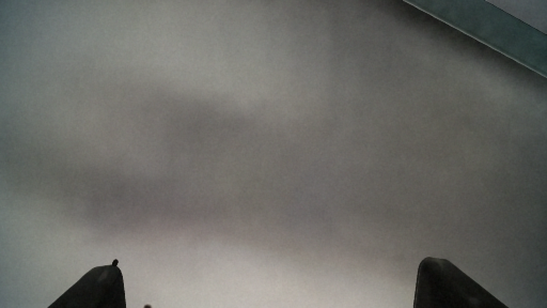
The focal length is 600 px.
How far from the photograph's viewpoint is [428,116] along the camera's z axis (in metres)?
0.18

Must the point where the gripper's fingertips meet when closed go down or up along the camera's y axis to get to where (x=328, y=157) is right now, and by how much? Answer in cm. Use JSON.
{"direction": "up", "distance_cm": 2.8}

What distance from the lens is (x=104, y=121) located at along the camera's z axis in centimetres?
17.0

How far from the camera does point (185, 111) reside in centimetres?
17.2

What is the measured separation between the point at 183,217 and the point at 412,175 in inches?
2.82

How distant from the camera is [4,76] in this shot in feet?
0.53

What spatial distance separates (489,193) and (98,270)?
0.418ft

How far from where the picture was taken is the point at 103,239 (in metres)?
0.18

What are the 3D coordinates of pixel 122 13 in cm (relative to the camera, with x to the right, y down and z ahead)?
(-4.0, -3.7, 16.1)

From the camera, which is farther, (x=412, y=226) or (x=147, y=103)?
(x=412, y=226)

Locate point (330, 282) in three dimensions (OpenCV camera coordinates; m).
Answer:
(0.019, 0.042, 0.195)

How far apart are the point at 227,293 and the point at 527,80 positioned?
4.45 inches

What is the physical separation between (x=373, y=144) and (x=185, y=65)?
60mm

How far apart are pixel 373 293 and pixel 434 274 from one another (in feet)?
0.31

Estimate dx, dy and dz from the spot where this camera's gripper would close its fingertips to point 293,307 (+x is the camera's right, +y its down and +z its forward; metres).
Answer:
(0.007, 0.021, 0.074)

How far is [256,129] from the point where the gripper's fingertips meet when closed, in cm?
6.4

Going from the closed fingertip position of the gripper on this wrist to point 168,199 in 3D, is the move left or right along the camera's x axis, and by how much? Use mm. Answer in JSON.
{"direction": "left", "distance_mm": 31}

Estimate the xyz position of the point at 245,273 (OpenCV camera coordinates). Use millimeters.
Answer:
(-9, 38, 191)

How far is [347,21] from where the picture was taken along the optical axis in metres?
0.17

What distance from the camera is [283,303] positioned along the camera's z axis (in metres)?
0.20

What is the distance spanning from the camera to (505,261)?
0.657ft

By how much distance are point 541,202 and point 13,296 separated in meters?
0.17

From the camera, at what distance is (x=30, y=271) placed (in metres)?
0.18
